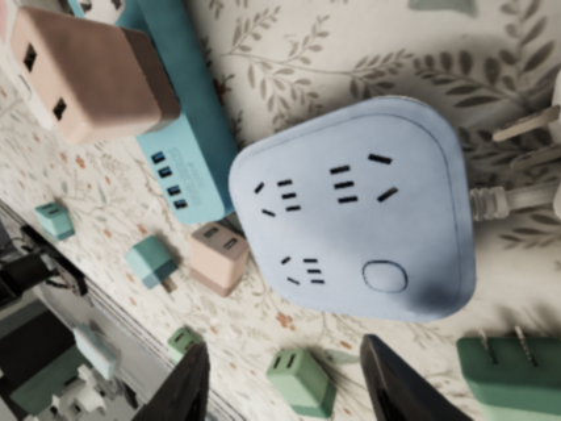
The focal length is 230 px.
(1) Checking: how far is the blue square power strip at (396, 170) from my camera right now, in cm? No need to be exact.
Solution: 8 cm
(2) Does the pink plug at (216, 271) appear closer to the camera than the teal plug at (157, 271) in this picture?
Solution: Yes
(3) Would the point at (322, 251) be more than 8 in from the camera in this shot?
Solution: No
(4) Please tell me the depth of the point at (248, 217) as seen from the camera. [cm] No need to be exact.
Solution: 12 cm
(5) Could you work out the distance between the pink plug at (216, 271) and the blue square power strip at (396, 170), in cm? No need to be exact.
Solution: 13 cm
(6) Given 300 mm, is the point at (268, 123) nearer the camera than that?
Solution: Yes
